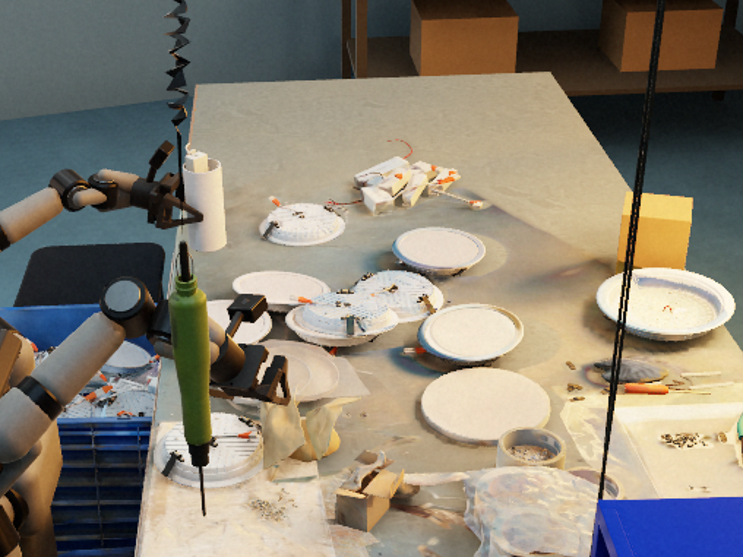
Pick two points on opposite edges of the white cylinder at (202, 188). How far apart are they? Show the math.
Real size ≈ 18.5 cm
Edge pixels: (200, 152), (207, 251)
Apparent size = sqrt((207 - 200)^2 + (251 - 152)^2) = 99 px
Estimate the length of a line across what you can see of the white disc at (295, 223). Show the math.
Real size ≈ 16.5 cm
Edge pixels: (264, 218), (343, 231)
Apparent size = sqrt((343 - 264)^2 + (231 - 218)^2) = 80 px
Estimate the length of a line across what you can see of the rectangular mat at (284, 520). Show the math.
Real size ≈ 30.7 cm
Edge pixels: (148, 505), (362, 530)
Apparent size = sqrt((362 - 148)^2 + (530 - 505)^2) = 215 px
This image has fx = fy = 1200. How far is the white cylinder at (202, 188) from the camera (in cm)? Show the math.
Distance from the camera = focal length * real size / apparent size = 1200 * 18.5 / 99 = 224.2 cm
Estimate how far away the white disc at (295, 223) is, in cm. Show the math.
Distance from the camera = focal length * real size / apparent size = 1200 * 16.5 / 80 = 247.5 cm
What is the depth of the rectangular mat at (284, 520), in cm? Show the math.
Distance from the camera = focal length * real size / apparent size = 1200 * 30.7 / 215 = 171.3 cm
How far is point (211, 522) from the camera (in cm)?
165.5
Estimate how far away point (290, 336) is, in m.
2.091
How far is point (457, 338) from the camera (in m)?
2.017
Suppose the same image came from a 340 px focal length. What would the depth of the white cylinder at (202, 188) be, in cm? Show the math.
Distance from the camera = focal length * real size / apparent size = 340 * 18.5 / 99 = 63.5 cm
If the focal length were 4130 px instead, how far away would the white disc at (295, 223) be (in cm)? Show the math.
Distance from the camera = focal length * real size / apparent size = 4130 * 16.5 / 80 = 851.8 cm
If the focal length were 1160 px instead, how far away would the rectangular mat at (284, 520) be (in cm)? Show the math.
Distance from the camera = focal length * real size / apparent size = 1160 * 30.7 / 215 = 165.6 cm
